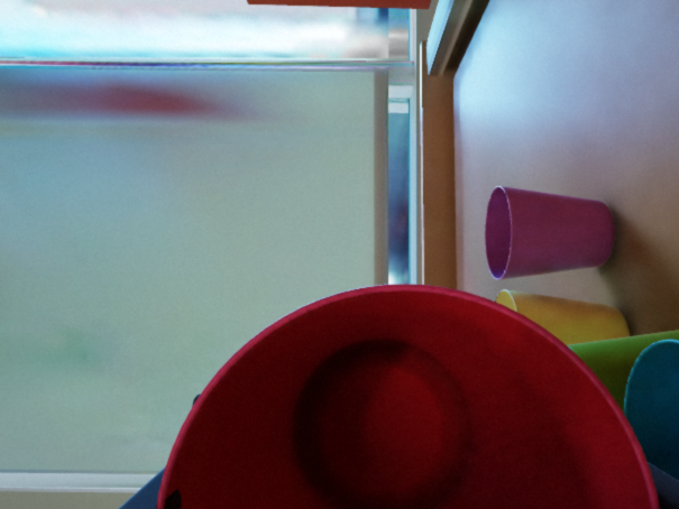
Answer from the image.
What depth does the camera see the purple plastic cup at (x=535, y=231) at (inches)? 15.3
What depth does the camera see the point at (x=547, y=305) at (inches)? 15.0
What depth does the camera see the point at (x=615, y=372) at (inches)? 10.5
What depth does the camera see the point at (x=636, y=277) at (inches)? 14.5
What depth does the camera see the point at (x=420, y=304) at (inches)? 4.0
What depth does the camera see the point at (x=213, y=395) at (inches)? 3.5
